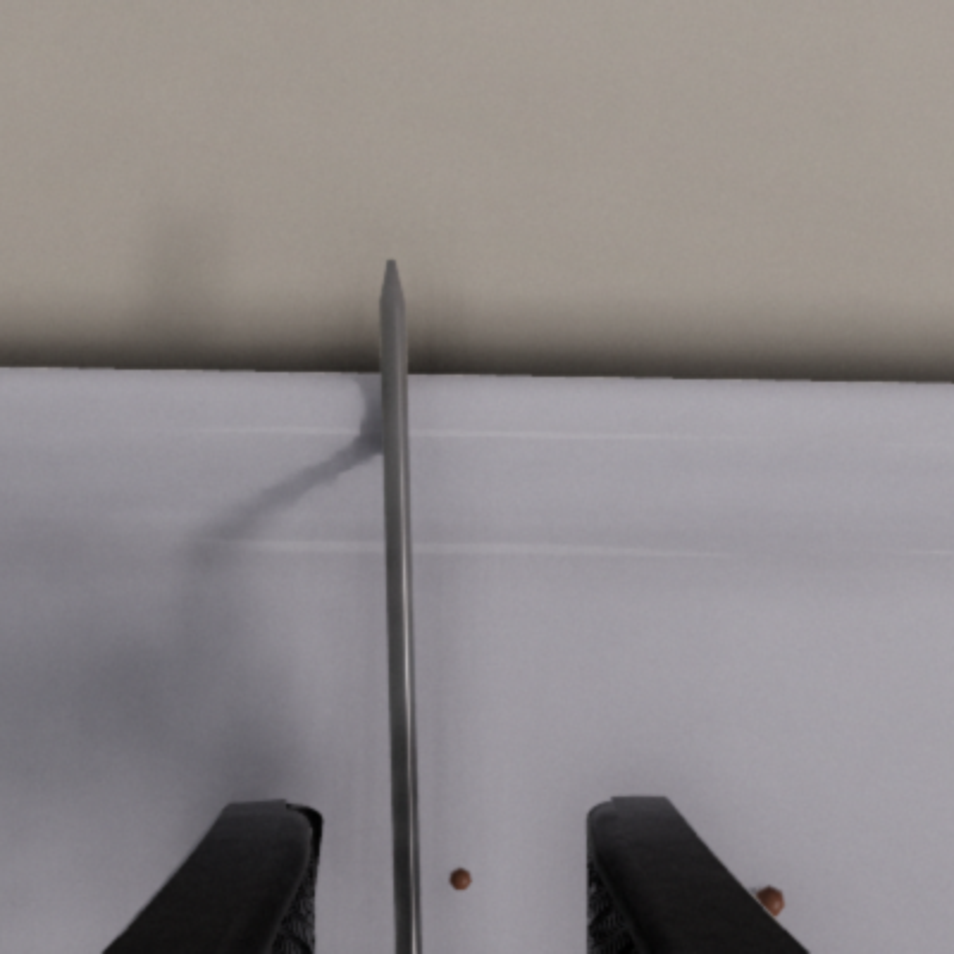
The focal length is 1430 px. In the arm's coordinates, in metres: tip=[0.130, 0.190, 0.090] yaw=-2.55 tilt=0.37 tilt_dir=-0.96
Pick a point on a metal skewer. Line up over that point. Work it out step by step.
Metal skewer: at (397, 568)
Spot straight below the gripper: (451, 832)
Error right in the image ≈ -0.004 m
Error up in the image ≈ 0.028 m
Image right, in the arm's axes = (cos(yaw), sin(yaw)) = (cos(-2.55), sin(-2.55)) = (-0.830, -0.558)
Image up, in the arm's axes = (-sin(yaw), cos(yaw)) = (0.558, -0.830)
Move = error right × image right + error up × image up = -0.004 × (-0.830, -0.558) + 0.028 × (0.558, -0.830) = (0.019, -0.021) m
Target = tip + move = (0.130, 0.190) + (0.019, -0.021) = (0.149, 0.169) m
Distance to move = √(0.019² + (-0.021)²) = 0.028 m
Lined up before the move (within 0.02 m)? 0.028 ≥ 0.02, so no
